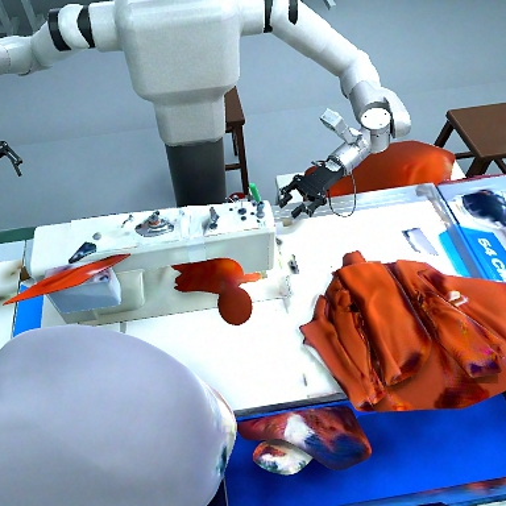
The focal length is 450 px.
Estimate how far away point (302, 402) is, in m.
0.94
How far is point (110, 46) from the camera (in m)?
1.00
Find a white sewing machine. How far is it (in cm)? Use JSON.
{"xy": [123, 293], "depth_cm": 100.6}
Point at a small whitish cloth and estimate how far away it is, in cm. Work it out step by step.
Pixel: (280, 461)
Edges: (258, 446), (301, 467)
Span in pixels = √((301 - 258)² + (467 - 446)²) = 48 px
Physical span ≈ 8.8 cm
Depth = focal length · physical span / span in pixels = 450 · 8.8 / 48 = 82.5 cm
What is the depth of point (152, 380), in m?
0.70
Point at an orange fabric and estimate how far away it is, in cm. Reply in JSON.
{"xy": [409, 348], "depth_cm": 88.8}
